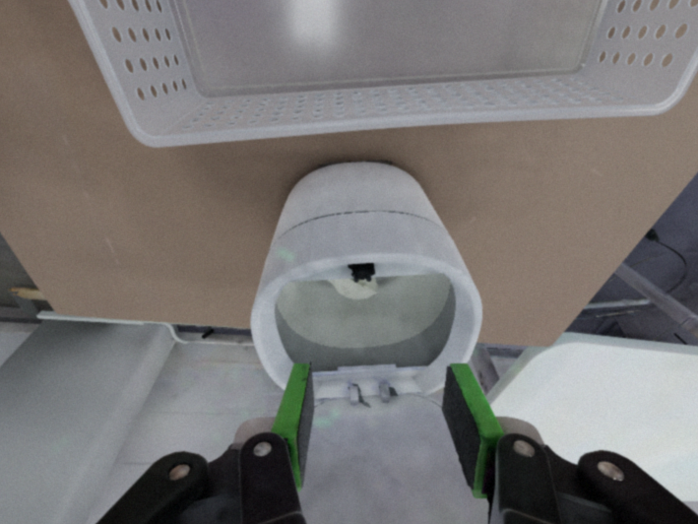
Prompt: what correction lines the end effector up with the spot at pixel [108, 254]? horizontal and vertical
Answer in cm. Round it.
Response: left 24, up 1

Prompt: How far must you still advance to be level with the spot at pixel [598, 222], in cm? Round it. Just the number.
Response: 19

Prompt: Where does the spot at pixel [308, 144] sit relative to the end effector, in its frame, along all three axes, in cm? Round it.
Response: left 5, up 10, forward 16

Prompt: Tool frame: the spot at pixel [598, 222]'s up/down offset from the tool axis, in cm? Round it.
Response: up 4

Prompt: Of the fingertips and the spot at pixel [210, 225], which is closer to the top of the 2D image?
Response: the spot at pixel [210, 225]

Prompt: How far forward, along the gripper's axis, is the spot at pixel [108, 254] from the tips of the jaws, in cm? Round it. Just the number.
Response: 18

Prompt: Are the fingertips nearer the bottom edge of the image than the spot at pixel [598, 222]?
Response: yes

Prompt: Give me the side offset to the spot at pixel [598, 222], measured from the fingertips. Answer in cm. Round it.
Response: right 22

